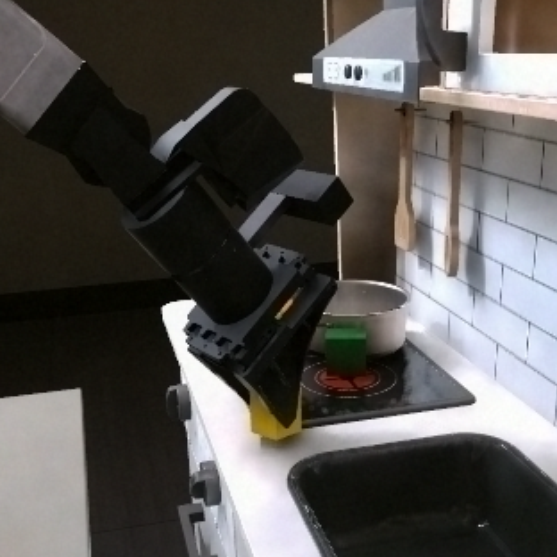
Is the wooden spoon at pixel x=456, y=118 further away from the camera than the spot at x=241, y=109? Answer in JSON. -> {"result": true}
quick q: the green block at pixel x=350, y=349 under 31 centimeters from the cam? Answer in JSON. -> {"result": false}
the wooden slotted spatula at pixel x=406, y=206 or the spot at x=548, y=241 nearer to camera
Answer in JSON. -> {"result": "spot at x=548, y=241"}
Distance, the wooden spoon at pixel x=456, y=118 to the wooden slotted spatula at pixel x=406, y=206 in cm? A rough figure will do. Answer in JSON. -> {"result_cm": 15}
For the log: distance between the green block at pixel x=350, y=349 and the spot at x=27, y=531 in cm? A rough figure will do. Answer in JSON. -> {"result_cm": 35}
